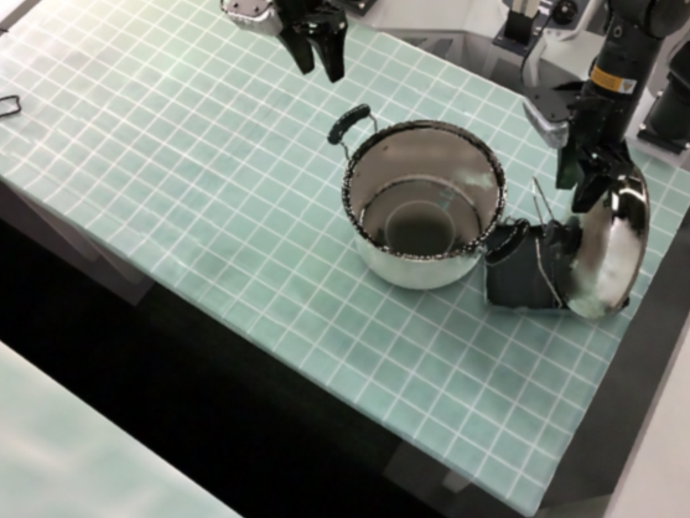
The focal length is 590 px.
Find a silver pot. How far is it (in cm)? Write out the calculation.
Pixel: (379, 206)
Endpoints: (389, 126), (463, 274)
Size in pixels = sqrt((463 - 389)^2 + (274 - 126)^2) = 165 px
Real size ≈ 23.9 cm
Depth = focal length * real size / size in pixels = 590 * 23.9 / 165 = 85.5 cm
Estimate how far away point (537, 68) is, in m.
1.11
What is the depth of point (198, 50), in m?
1.09
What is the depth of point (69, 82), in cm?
107.1
